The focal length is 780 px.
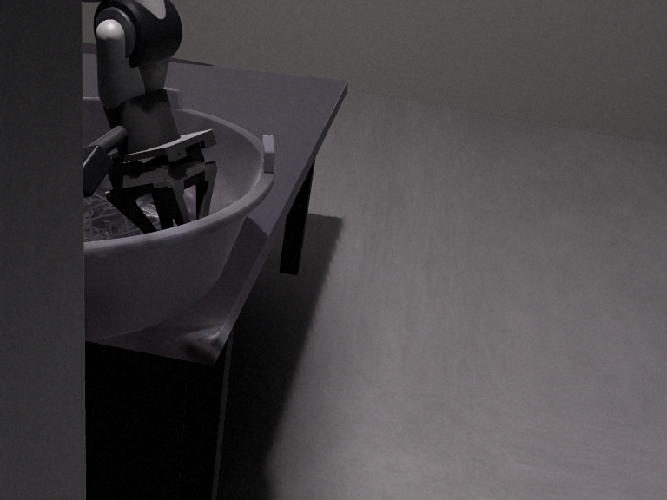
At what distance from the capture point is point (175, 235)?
618 mm

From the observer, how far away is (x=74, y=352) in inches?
13.09

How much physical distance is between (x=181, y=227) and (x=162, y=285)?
0.224ft

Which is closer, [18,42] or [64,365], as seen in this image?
[18,42]

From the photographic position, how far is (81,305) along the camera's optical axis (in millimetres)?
331

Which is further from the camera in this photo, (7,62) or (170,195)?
(170,195)

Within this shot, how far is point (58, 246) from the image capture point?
0.961 feet

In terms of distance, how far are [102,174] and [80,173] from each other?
33.4cm

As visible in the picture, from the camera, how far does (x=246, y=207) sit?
2.226 feet

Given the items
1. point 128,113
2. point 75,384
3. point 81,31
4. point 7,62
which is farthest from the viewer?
point 128,113

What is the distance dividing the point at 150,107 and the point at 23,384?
0.42 metres

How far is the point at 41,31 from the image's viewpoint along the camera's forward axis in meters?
0.25

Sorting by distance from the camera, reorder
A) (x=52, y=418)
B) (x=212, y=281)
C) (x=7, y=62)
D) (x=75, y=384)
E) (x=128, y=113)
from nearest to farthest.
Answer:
(x=7, y=62), (x=52, y=418), (x=75, y=384), (x=128, y=113), (x=212, y=281)

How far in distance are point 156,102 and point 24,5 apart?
0.45m

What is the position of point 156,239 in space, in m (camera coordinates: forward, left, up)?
(0.609, 0.138, 0.008)

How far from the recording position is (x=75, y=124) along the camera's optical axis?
288mm

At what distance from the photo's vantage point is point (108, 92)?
2.149ft

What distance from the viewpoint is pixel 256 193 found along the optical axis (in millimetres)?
704

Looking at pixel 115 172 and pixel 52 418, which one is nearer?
pixel 52 418

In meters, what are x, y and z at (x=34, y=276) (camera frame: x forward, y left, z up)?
(0.275, 0.105, -0.009)

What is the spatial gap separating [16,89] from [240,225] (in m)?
0.50

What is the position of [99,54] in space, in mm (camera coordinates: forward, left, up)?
(635, 190, 159)

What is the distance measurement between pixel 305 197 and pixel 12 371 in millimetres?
1318
